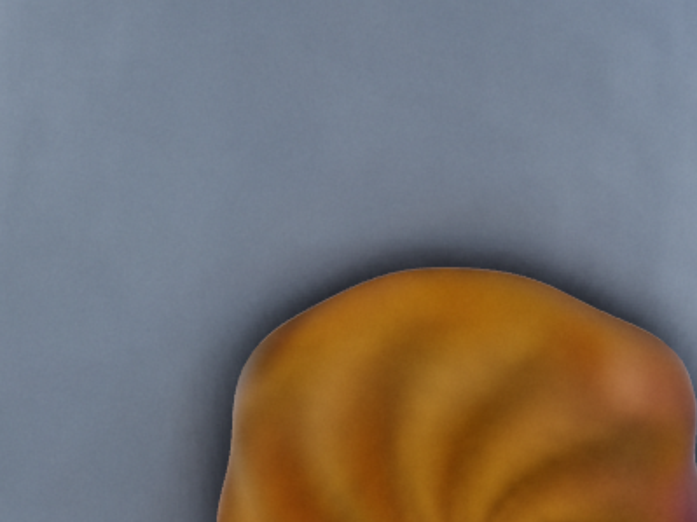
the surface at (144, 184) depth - 5.0 inches
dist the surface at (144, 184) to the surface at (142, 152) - 0.1 inches
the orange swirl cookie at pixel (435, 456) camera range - 4.7 inches
